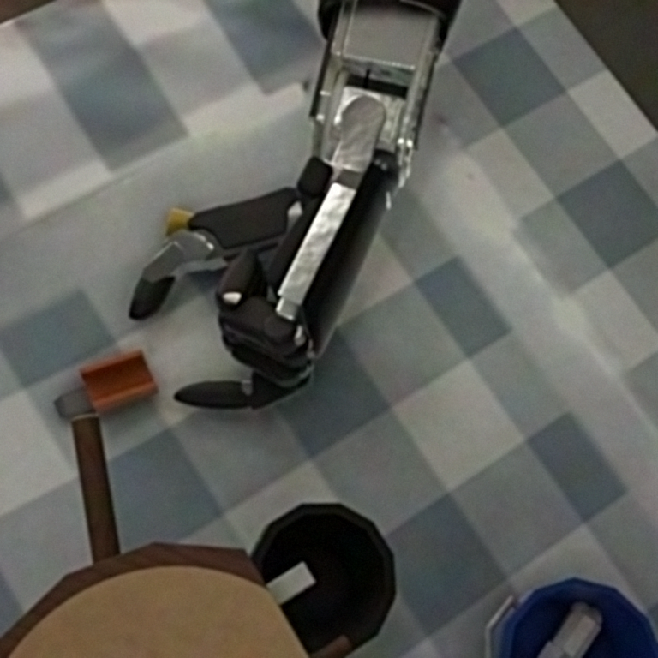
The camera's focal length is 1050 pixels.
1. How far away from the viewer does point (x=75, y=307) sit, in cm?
From the lens, point (x=75, y=307) is about 56.7 cm away.
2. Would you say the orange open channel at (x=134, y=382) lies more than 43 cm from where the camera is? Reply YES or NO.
YES
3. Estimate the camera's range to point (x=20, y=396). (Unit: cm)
The distance from the camera to point (x=20, y=396) is 54.7 cm.
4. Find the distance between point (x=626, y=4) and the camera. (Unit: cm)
Measured from the camera, point (x=626, y=4) is 163.1 cm away.
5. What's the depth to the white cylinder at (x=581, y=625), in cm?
In camera coordinates, the white cylinder at (x=581, y=625) has a depth of 52.8 cm.
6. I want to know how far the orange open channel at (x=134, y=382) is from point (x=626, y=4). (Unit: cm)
Between the orange open channel at (x=134, y=382) and point (x=626, y=4), the distance is 132.9 cm.
